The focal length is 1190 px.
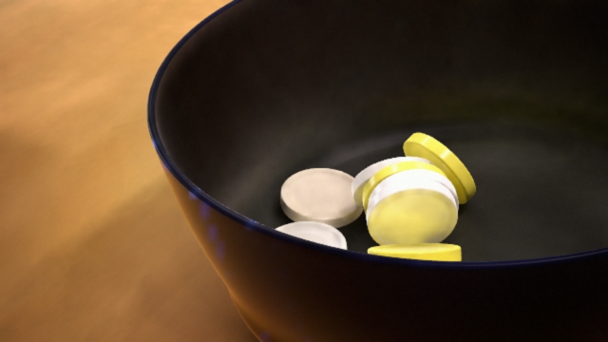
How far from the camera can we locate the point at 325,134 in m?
0.393

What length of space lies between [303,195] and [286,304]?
0.097m

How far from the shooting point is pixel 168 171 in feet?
0.951

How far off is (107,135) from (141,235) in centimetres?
6.7

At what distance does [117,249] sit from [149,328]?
0.042m

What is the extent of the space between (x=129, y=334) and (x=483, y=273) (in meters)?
0.130

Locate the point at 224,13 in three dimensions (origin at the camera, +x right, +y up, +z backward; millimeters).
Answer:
(-24, 48, -360)

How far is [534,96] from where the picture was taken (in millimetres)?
393

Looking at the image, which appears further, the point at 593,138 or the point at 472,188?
the point at 593,138

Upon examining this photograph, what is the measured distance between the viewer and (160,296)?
0.354m

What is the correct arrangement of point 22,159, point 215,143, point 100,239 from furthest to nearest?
point 22,159, point 100,239, point 215,143

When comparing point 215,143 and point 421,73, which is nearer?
point 215,143

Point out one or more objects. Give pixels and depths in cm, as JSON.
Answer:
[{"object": "yellow coin", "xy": [392, 169], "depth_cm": 34.5}]

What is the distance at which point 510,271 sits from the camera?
246 millimetres

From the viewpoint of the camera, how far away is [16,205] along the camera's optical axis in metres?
0.402

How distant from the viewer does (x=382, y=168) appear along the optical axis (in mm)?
350

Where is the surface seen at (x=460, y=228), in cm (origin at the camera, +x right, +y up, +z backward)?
(4.7, -1.7, -36.1)

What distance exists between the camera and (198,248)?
373 millimetres
